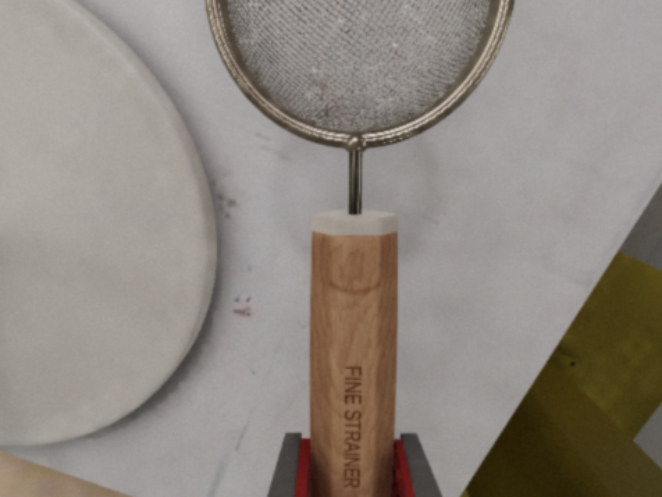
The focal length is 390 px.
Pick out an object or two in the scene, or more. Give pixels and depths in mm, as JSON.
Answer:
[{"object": "small mesh strainer", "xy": [358, 298], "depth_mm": 92}]

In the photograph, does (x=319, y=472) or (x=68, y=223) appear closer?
(x=319, y=472)

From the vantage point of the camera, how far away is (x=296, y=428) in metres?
0.194

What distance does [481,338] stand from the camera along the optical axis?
179mm

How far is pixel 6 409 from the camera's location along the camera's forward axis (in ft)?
0.602

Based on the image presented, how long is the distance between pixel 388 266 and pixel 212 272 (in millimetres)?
98

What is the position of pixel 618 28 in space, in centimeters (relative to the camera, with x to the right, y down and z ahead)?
(10.8, -8.3, 14.6)

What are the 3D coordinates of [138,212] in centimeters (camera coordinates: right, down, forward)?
(-7.8, -1.5, 15.7)

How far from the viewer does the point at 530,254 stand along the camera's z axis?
0.553 ft

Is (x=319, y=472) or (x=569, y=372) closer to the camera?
(x=319, y=472)

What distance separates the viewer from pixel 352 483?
0.104m

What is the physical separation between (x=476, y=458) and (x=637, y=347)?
526 mm

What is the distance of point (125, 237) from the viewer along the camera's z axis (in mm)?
160

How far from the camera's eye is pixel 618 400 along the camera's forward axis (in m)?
0.585

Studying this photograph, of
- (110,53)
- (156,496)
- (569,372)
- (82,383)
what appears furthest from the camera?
(569,372)

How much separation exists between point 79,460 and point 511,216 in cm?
24.4

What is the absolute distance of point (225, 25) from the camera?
0.290 ft

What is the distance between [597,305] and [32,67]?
0.651m
